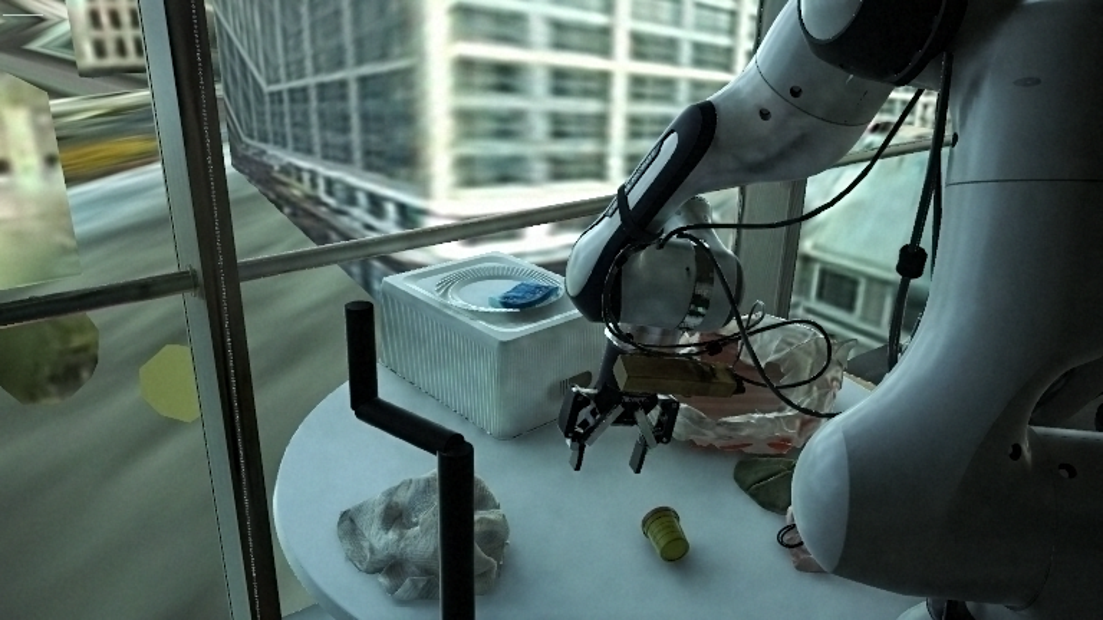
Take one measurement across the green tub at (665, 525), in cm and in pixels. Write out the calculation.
Real size ≈ 6.3 cm
Edge pixels: (655, 513), (679, 560)
Apparent size = √((679 - 655)² + (560 - 513)²) = 53 px
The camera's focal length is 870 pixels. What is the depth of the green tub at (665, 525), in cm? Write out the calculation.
Distance from the camera = focal length × real size / apparent size = 870 × 6.3 / 53 = 103.4 cm
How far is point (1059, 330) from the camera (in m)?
0.461
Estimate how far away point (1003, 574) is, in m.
0.477
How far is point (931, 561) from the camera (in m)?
0.479
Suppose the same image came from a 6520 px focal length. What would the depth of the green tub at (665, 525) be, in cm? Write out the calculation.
Distance from the camera = focal length × real size / apparent size = 6520 × 6.3 / 53 = 775.0 cm
